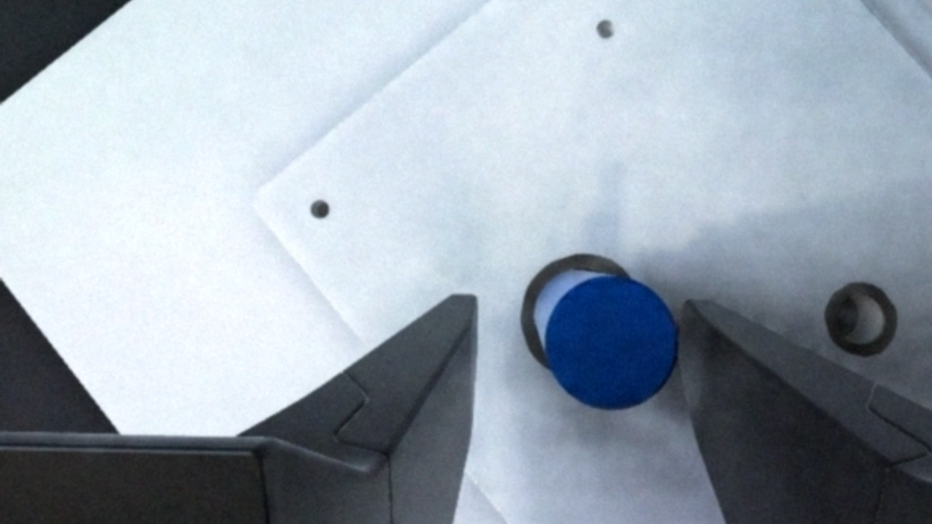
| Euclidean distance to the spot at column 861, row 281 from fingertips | 5 cm. |
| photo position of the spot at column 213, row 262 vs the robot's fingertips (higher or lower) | Higher. |
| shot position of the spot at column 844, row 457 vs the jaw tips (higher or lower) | Lower. |
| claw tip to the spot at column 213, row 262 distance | 7 cm. |
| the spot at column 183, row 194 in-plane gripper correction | 7 cm to the left, 1 cm up. |
